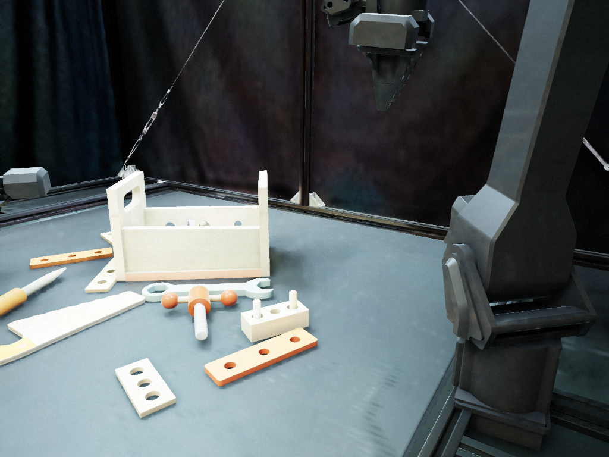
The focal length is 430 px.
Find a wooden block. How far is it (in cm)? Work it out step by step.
Location: (283, 319)
Edge pixels: (241, 324), (304, 306)
Size in the image = sqrt((304 - 241)^2 + (324 - 306)^2) = 66 px
True size: about 7.0 cm
Distance = focal length * true size / size in the image = 430 * 7.0 / 66 = 45.6 cm
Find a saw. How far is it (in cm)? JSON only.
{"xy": [82, 318], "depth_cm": 47.2}
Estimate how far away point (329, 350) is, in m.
0.425
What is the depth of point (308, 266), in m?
0.629
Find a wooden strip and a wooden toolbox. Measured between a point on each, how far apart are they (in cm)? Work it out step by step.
Wooden strip: at (279, 344), depth: about 42.3 cm
Wooden toolbox: at (184, 259), depth: about 57.9 cm
Offset across the image: about 15.7 cm
Depth offset = 57.9 - 42.3 = 15.6 cm
Distance = sqrt(offset across the image^2 + depth offset^2) = sqrt(15.7^2 + 15.6^2) = 22.1 cm
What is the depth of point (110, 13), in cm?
106.7
